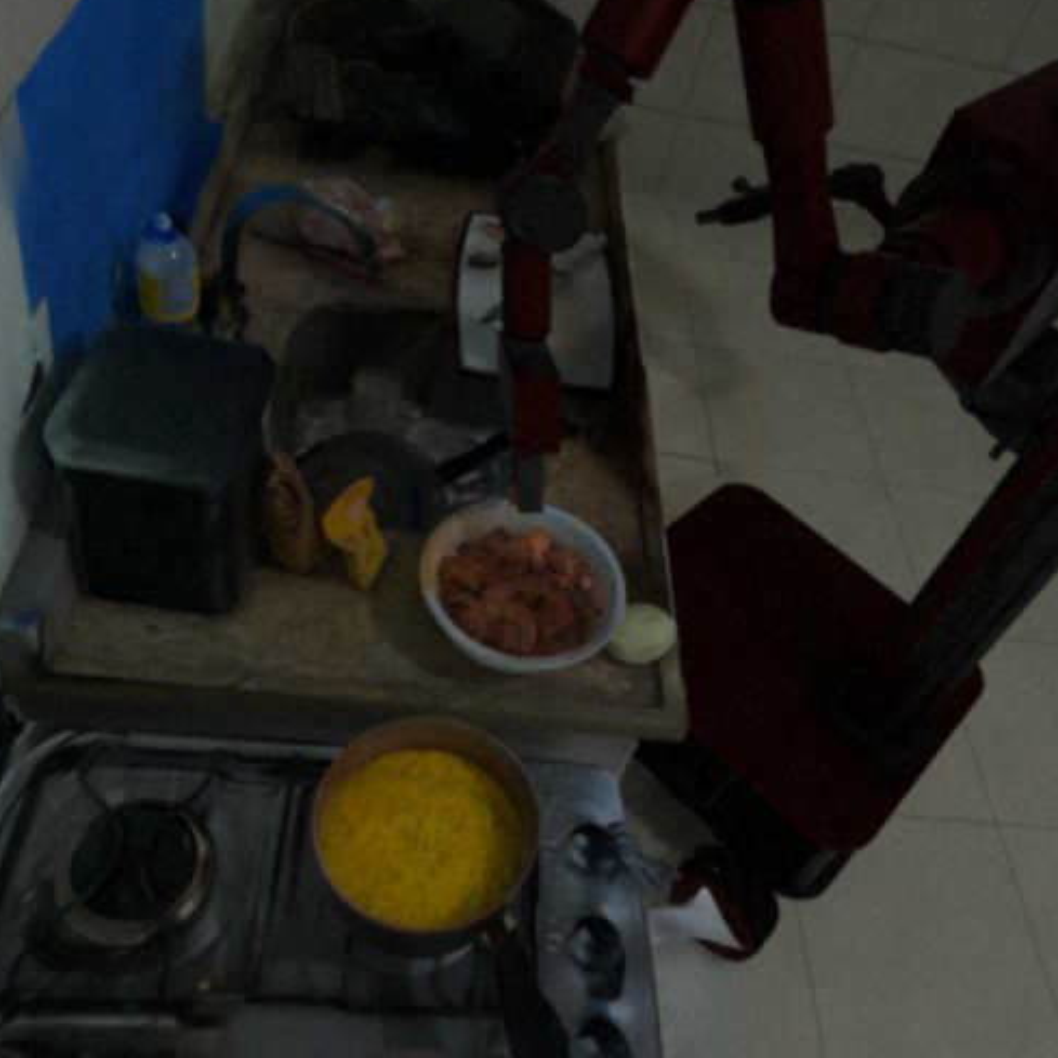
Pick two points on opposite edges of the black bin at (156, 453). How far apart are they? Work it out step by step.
Actual size ≈ 26.3 cm
Opposite edges: (142, 605), (166, 326)
Size in pixels = √((166 − 142)² + (605 − 326)²) = 280 px
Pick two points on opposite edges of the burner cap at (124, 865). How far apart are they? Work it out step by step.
Actual size ≈ 9.0 cm
Opposite edges: (115, 919), (135, 804)
Size in pixels = √((135 − 115)² + (919 − 804)²) = 117 px
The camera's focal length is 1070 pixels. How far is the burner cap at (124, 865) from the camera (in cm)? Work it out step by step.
Depth = focal length × actual size ÷ size in pixels = 1070 × 9.0 ÷ 117 = 82.3 cm
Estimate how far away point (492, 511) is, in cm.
112.5
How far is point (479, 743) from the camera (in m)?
0.898
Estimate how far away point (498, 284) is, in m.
1.496
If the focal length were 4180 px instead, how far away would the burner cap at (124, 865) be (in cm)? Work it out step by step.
Depth = focal length × actual size ÷ size in pixels = 4180 × 9.0 ÷ 117 = 321.5 cm
